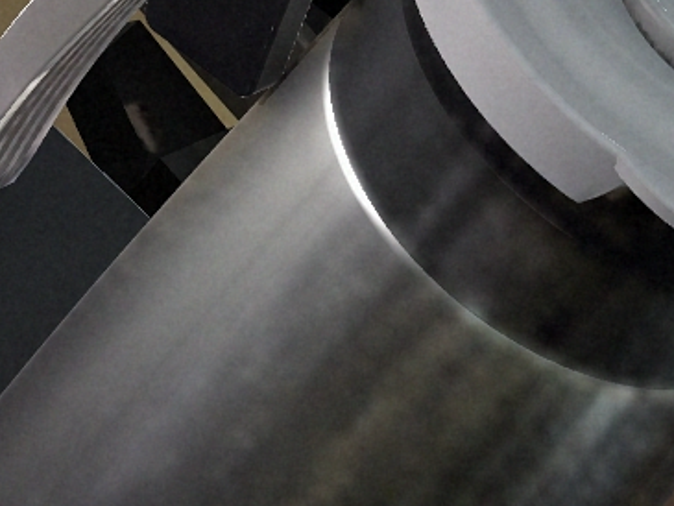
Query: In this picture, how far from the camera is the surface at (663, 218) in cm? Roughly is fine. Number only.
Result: 59
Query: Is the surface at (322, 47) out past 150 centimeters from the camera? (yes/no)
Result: No
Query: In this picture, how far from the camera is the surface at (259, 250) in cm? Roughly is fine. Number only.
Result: 64
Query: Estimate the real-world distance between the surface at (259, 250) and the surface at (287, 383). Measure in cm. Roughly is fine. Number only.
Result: 2
